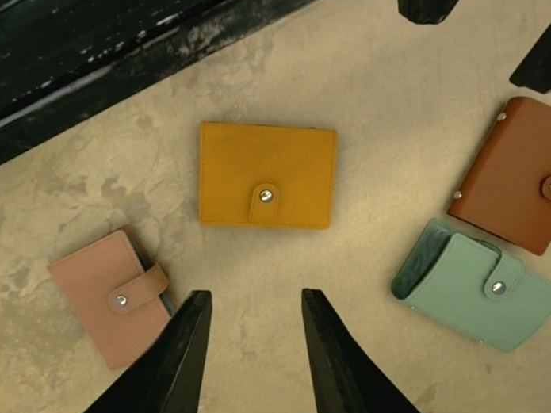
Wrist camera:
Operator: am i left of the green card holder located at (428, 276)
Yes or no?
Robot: yes
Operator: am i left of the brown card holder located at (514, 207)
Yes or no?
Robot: yes
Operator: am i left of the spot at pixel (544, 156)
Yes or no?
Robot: yes
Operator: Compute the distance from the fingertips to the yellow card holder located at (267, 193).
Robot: 9.6 cm
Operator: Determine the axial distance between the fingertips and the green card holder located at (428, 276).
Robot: 8.3 cm
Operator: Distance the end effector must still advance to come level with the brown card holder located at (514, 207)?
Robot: 9.6 cm
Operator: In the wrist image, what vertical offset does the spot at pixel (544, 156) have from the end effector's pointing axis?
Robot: up by 6.2 cm
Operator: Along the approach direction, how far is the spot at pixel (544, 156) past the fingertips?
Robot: 9.9 cm
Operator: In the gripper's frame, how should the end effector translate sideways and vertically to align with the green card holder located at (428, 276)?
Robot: right by 13.3 cm, then down by 3.0 cm
